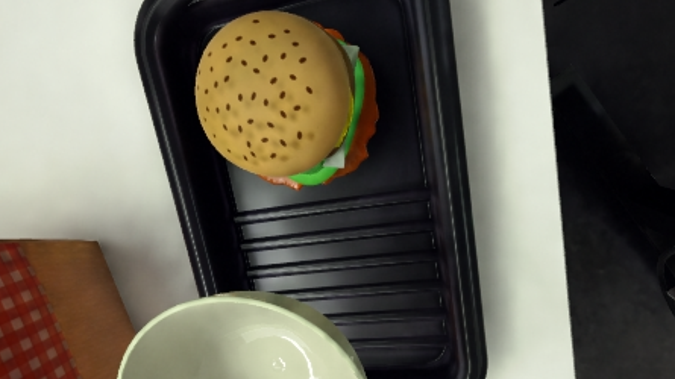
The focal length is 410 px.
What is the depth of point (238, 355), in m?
0.15
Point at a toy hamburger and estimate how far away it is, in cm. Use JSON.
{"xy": [290, 115], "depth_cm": 15.2}
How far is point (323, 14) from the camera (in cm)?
20.4
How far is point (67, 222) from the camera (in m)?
0.27
